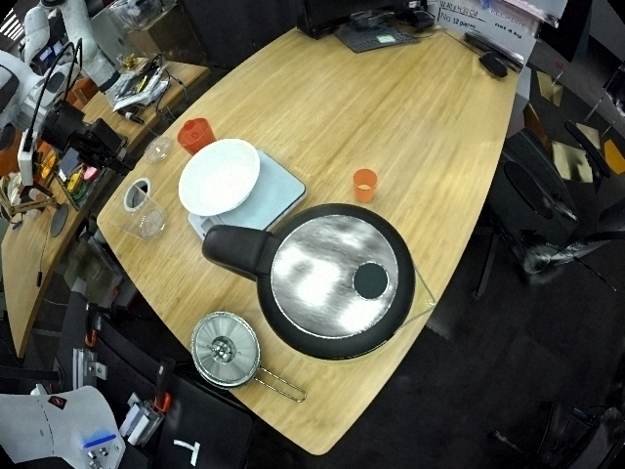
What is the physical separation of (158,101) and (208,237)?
3.075 feet

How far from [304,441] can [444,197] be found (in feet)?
1.571

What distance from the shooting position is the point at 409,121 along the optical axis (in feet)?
1.634

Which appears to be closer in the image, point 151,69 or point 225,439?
point 225,439

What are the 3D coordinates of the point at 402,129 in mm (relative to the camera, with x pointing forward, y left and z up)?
(492, -190, 221)

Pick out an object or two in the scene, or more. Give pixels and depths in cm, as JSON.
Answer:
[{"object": "black chair", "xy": [529, 214], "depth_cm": 65.9}, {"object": "white bowl", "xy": [210, 179], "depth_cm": 46.7}, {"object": "glass kettle", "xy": [327, 293], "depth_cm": 16.8}]

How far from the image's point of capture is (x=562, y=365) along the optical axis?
79.2 centimetres

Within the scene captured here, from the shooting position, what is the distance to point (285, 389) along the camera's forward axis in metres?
0.352

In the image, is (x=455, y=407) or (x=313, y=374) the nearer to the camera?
(x=313, y=374)

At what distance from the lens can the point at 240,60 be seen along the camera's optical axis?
1.709 m

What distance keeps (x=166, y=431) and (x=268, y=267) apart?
1.467ft

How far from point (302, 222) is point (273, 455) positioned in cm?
124.8

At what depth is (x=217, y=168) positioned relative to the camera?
470mm

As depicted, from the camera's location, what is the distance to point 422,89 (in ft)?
1.747

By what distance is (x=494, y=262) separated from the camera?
1.062 meters

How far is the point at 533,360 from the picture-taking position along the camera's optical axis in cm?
85.2

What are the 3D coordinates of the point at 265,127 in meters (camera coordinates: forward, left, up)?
(0.539, 0.106, 0.239)

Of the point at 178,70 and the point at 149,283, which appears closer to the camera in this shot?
the point at 149,283
